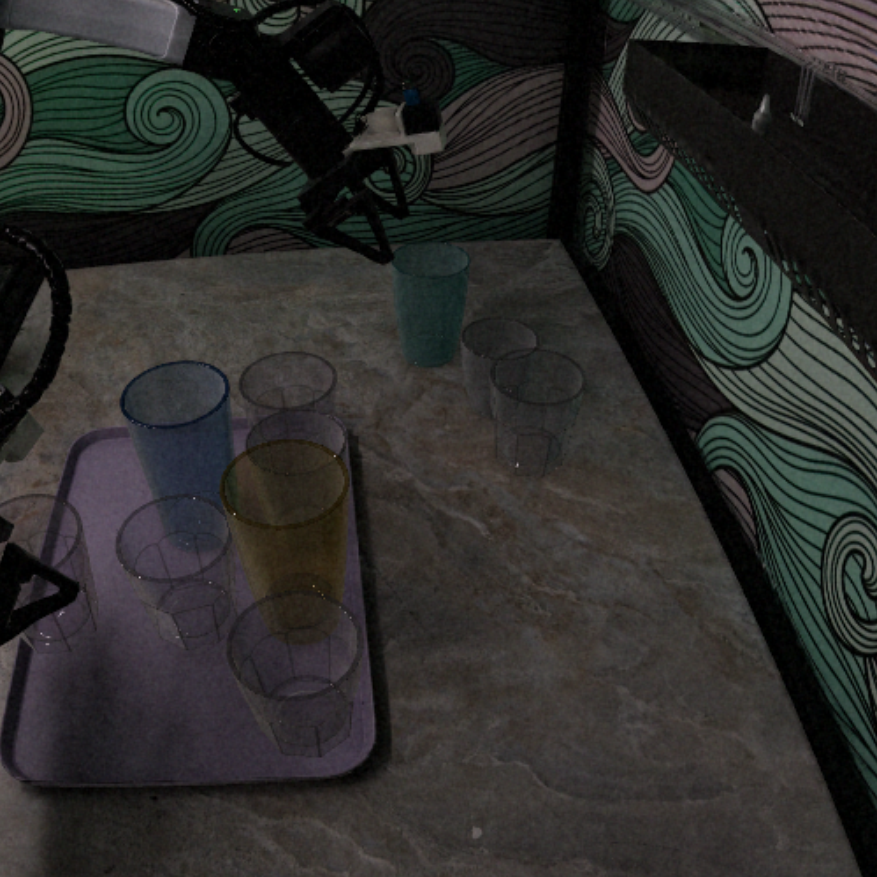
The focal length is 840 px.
The distance from the clear glass located at column 185, row 535 to the teal glass located at column 422, row 271 is 40.3 centimeters.
The actual length of the teal glass located at column 422, row 271 is close to 13.2 centimeters.
The length of the tall clear glass located at column 531, row 422 is about 11.5 centimeters.
Comparing how far the teal glass located at column 422, row 271 and the tall clear glass located at column 531, row 422 are from the camera, the nearer is the tall clear glass.
The physical width of the tall clear glass located at column 531, row 422 comes out to 7.3 centimeters.
The actual distance between the tall clear glass located at column 531, row 422 and the yellow glass located at column 264, row 500 is close to 24.0 centimeters.
